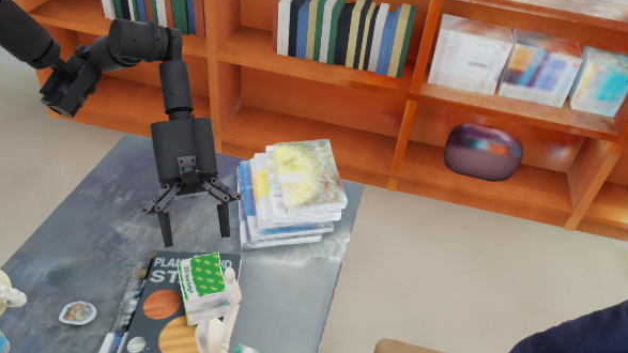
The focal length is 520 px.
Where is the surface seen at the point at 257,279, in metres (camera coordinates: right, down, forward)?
(-0.110, 0.202, 1.029)

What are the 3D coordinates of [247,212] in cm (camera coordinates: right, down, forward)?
(-14.0, 7.6, 110.9)

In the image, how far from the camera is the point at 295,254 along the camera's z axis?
108.3 centimetres

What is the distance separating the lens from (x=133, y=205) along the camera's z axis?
1.15 m

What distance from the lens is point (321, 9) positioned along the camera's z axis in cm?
193.8

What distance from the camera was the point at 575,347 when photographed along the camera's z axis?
952mm

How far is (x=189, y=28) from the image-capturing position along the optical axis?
2149 mm

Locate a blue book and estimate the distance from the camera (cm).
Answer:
(325, 226), 109.5 cm

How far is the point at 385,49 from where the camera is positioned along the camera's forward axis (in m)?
1.97

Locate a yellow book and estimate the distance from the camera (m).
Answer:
[304,170], 1.110 m

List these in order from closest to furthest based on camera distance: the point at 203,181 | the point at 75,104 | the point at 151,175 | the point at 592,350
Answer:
the point at 203,181 → the point at 592,350 → the point at 75,104 → the point at 151,175

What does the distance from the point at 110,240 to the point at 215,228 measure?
206 millimetres

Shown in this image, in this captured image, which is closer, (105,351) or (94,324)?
(105,351)

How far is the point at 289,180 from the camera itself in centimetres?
108.5

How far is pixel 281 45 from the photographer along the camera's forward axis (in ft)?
6.81

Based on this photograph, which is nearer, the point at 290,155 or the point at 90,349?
the point at 90,349

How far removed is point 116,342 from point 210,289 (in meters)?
0.18

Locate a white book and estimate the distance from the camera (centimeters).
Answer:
[274, 197], 107.3 centimeters

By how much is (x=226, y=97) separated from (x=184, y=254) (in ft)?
4.70

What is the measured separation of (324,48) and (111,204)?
3.813ft
